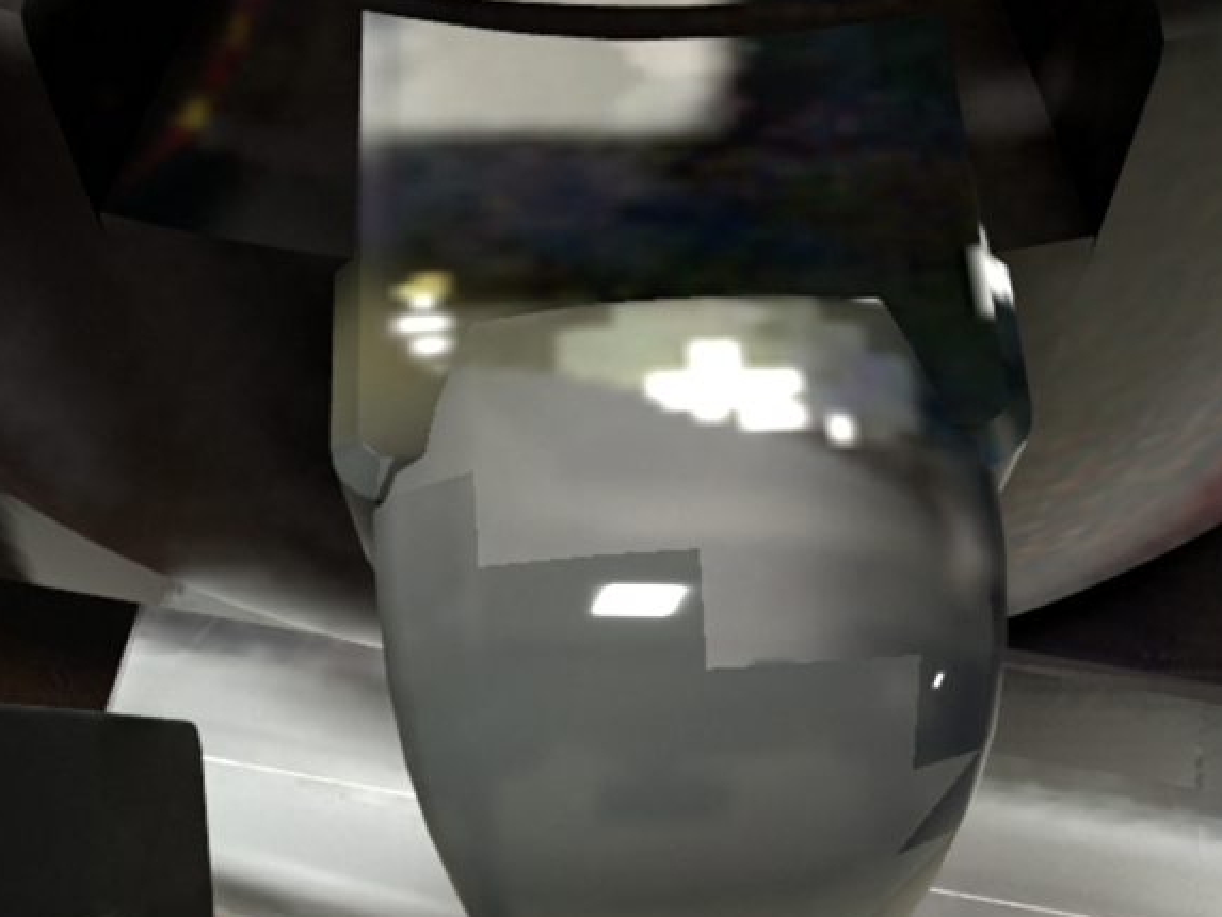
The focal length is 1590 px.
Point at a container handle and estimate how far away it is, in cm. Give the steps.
Pixel: (694, 570)
Edges: (377, 596), (1006, 598)
Size in pixels = sqrt((1006 - 377)^2 + (598 - 596)^2) = 629 px
True size ≈ 3.7 cm
Distance = focal length * true size / size in pixels = 1590 * 3.7 / 629 = 9.4 cm
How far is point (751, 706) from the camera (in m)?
0.09
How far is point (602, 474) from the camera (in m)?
0.09
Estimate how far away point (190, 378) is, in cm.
11.9
